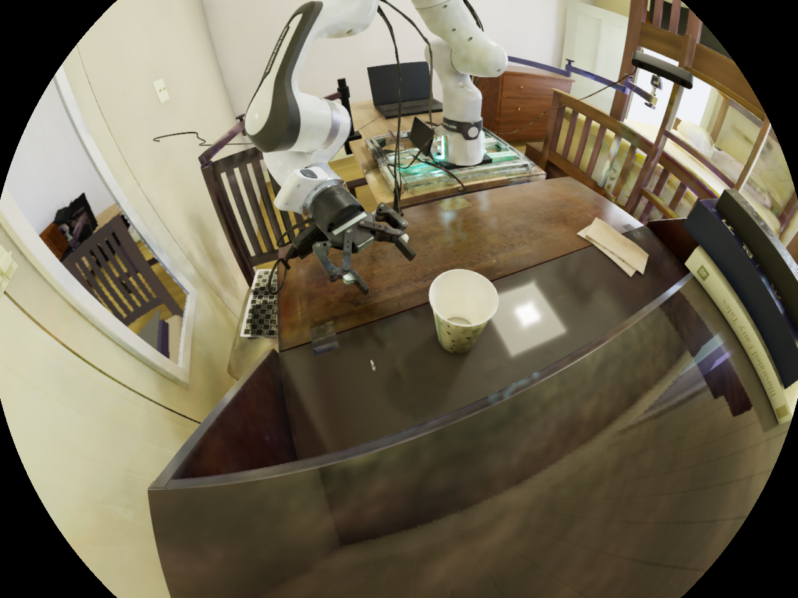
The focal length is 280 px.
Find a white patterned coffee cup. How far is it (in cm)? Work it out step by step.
Location: (471, 307)
Endpoints: (456, 269), (474, 343)
Apparent size = √((474 − 456)² + (343 − 269)²) = 76 px
Actual size ≈ 10.7 cm
Distance = focal length × actual size / apparent size = 280 × 10.7 / 76 = 39.4 cm
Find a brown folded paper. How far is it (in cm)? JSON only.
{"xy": [636, 257], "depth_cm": 49.5}
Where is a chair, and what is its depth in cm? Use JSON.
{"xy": [223, 207], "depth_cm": 78.9}
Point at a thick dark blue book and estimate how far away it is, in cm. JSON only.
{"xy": [709, 232], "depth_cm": 13.9}
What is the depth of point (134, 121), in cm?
52.9
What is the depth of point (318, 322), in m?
0.480
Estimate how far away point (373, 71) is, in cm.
119.8
